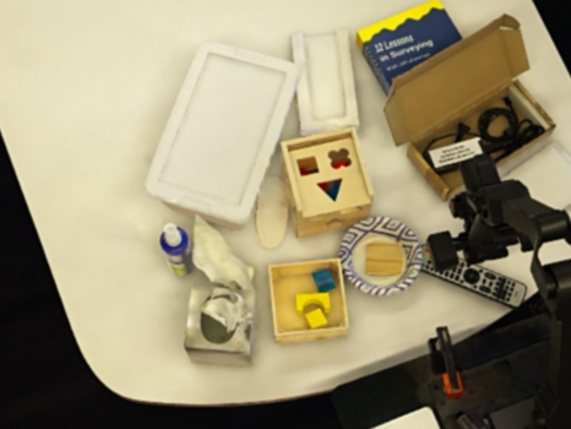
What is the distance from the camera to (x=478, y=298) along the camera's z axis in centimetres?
181.4

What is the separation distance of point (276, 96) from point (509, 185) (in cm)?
53.3

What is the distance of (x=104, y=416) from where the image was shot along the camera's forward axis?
2.489 meters

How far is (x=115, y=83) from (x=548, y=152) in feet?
2.855

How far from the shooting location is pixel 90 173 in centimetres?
191.3

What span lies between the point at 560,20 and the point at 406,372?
111.2 cm

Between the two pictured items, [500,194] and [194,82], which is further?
[194,82]

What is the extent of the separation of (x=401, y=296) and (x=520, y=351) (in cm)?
27.1

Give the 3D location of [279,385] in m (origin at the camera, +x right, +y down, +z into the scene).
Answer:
(-0.010, 0.306, 1.760)

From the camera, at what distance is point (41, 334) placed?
256.8 cm

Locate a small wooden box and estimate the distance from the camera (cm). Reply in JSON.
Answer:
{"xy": [288, 321], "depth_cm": 179.8}

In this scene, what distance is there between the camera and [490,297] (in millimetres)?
1792

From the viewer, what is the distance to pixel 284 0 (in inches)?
80.74

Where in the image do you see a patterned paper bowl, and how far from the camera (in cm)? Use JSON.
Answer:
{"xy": [379, 234], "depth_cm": 185.2}

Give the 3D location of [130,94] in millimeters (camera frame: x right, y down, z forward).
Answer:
(-315, -243, 1975)

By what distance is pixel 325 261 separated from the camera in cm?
177.7

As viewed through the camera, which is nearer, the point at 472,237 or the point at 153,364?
the point at 472,237

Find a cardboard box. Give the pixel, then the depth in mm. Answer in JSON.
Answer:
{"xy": [474, 87], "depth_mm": 1895}

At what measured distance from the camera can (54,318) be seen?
2.583 metres

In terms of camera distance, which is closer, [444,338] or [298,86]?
[444,338]
